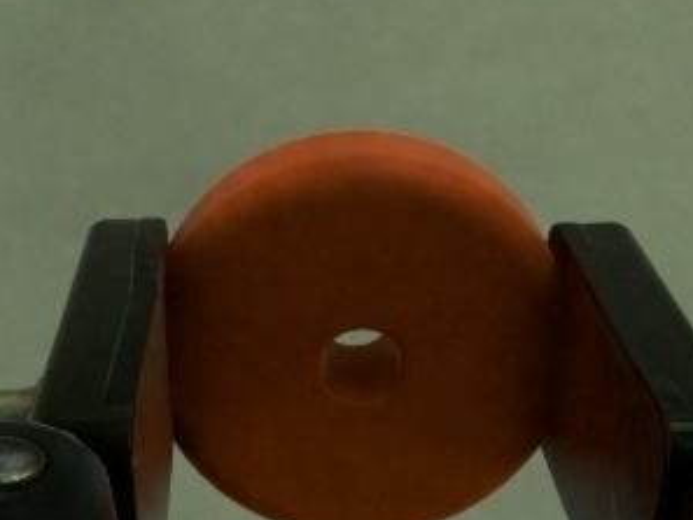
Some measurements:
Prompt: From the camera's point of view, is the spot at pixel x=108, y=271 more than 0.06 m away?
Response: yes

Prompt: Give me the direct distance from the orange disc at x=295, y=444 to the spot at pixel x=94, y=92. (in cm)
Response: 14.8

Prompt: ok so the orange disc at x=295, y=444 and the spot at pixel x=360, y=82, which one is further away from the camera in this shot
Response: spot at pixel x=360, y=82

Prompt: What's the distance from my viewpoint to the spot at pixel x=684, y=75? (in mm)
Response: 270

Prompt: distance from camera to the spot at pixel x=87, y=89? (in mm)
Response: 265

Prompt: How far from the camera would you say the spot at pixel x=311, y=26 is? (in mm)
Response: 262

